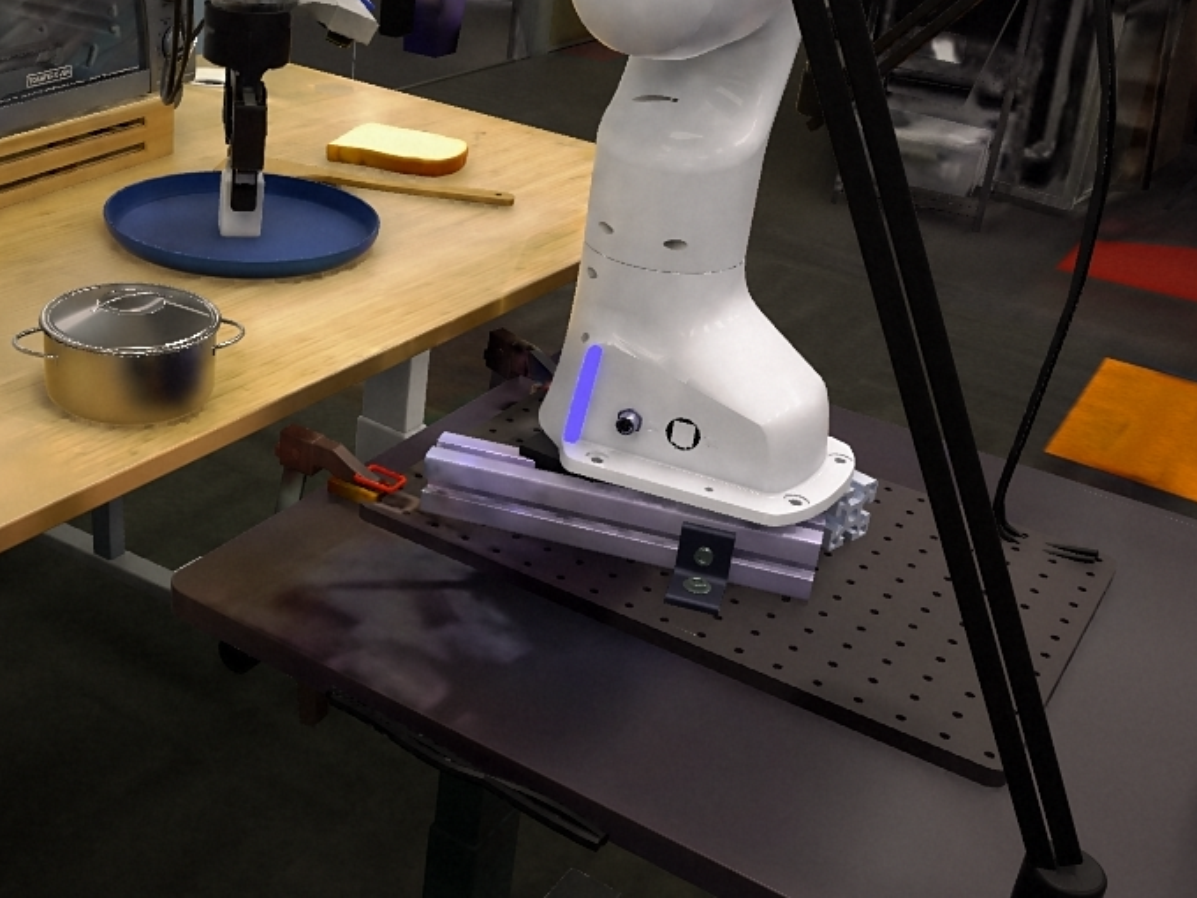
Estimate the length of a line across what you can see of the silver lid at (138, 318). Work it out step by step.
True size ≈ 12.0 cm
Edge pixels: (39, 318), (221, 318)
Size in pixels = 221 − 39 = 182 px
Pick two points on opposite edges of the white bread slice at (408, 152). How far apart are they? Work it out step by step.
True size ≈ 14.1 cm
Edge pixels: (334, 139), (466, 162)
Size in pixels = √((466 − 334)² + (162 − 139)²) = 134 px
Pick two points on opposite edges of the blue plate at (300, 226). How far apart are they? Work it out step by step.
True size ≈ 24.5 cm
Edge pixels: (104, 220), (378, 230)
Size in pixels = √((378 − 104)² + (230 − 220)²) = 274 px
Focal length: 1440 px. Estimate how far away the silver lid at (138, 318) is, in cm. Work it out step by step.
Distance = focal length × true size / size in pixels = 1440 × 12.0 / 182 = 94.9 cm
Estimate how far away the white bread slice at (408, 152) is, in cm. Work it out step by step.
Distance = focal length × true size / size in pixels = 1440 × 14.1 / 134 = 151.5 cm
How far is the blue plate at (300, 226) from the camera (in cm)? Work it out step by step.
Distance = focal length × true size / size in pixels = 1440 × 24.5 / 274 = 128.8 cm
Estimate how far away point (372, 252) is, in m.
1.275
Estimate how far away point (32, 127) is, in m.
1.319
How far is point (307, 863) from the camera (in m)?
1.728
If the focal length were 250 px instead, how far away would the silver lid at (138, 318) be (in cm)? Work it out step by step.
Distance = focal length × true size / size in pixels = 250 × 12.0 / 182 = 16.5 cm
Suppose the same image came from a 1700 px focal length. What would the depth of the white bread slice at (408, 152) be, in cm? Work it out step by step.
Distance = focal length × true size / size in pixels = 1700 × 14.1 / 134 = 178.9 cm
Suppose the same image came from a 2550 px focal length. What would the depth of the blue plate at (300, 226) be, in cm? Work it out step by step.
Distance = focal length × true size / size in pixels = 2550 × 24.5 / 274 = 228.0 cm
